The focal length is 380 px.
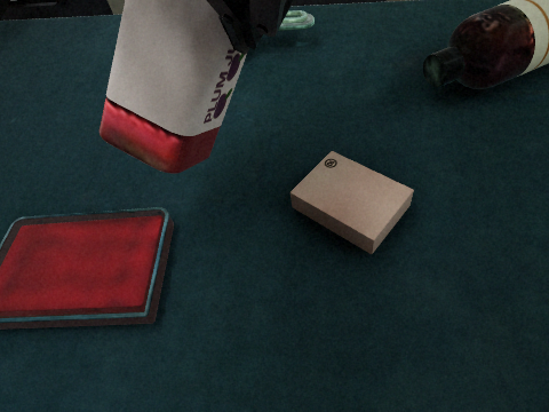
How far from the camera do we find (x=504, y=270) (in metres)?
0.245

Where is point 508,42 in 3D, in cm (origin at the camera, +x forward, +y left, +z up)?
(30.5, -18.8, 13.1)

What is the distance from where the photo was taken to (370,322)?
23.6 cm

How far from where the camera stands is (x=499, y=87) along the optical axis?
35.4 centimetres

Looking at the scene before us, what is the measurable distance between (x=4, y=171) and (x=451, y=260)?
0.396m

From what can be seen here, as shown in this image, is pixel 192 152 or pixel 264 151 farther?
pixel 264 151

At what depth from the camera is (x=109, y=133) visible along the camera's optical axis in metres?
0.222

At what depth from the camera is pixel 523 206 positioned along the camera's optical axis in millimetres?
273

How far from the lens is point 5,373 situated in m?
0.246

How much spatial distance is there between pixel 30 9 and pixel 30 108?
297 millimetres

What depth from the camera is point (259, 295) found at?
256 mm

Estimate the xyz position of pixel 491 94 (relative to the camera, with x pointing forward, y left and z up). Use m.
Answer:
(0.350, -0.199, 0.102)

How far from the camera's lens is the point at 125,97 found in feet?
0.691

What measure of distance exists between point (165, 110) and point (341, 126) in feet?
0.612

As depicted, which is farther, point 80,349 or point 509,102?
point 509,102

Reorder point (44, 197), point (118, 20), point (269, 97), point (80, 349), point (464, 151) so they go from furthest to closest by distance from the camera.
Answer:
point (118, 20), point (269, 97), point (44, 197), point (464, 151), point (80, 349)

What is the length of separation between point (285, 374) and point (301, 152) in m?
0.182
